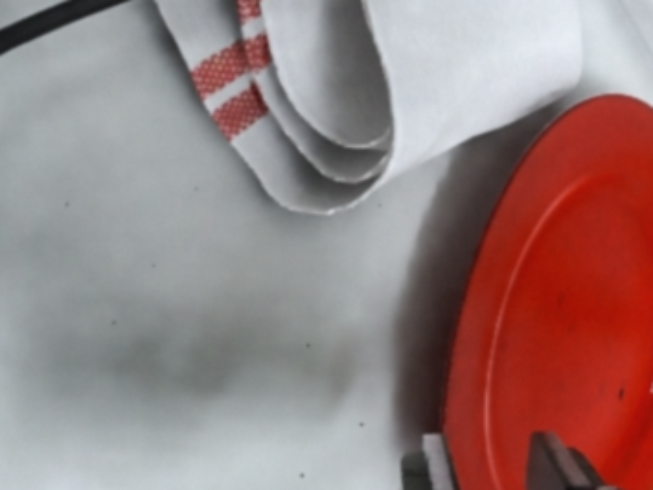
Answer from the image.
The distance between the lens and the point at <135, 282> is 15 centimetres.
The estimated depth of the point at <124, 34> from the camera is 14 centimetres.
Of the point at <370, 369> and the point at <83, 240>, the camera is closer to the point at <83, 240>.
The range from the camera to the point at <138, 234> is 15 centimetres.
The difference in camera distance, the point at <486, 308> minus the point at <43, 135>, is 6 centimetres.
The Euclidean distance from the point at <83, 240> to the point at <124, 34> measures 5 centimetres.
